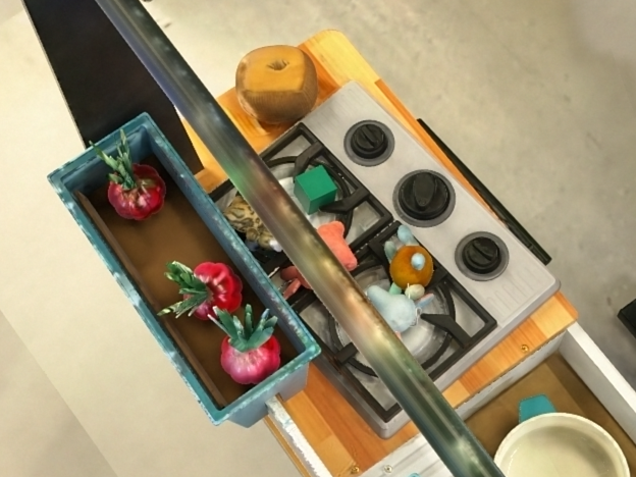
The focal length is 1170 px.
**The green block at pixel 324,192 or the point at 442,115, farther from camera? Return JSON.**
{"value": "point at 442,115"}

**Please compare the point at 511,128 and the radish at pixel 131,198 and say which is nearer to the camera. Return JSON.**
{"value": "radish at pixel 131,198"}

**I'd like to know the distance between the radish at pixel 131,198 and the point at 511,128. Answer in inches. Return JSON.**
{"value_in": 37.3}

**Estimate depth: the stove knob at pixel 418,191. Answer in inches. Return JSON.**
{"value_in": 43.5}

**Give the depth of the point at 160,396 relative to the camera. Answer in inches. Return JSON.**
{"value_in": 66.2}

